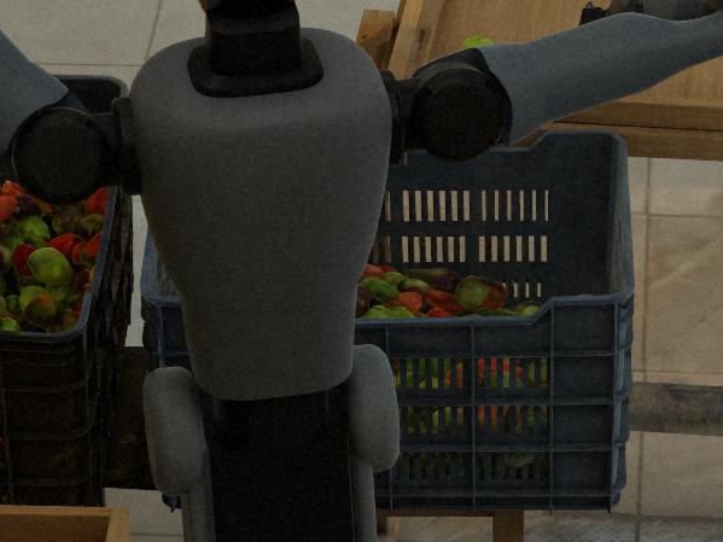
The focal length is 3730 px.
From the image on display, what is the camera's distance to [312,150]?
3.84 metres

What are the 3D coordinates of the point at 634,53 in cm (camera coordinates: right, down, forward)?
(28.8, -23.0, 394.5)

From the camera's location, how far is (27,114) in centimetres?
386.5

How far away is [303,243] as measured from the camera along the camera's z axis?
390.5 cm

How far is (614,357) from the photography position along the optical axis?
433.2 cm

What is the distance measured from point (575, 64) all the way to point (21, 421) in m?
0.83

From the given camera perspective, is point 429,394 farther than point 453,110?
Yes

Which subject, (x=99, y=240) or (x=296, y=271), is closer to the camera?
(x=296, y=271)

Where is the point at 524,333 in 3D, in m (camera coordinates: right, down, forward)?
(0.189, 0.073, 4.320)

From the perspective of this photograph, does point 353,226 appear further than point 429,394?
No

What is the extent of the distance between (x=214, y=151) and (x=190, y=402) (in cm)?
37.2

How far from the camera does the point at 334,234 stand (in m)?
3.91

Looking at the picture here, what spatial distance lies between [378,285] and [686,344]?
121.5 cm

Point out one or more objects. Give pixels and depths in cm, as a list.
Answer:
- blue crate (570,176): 464.0 cm

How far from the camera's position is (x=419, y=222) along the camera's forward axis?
4.68 meters

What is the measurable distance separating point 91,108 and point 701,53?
105.7 centimetres

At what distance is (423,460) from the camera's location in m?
4.46

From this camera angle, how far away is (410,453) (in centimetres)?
442.9
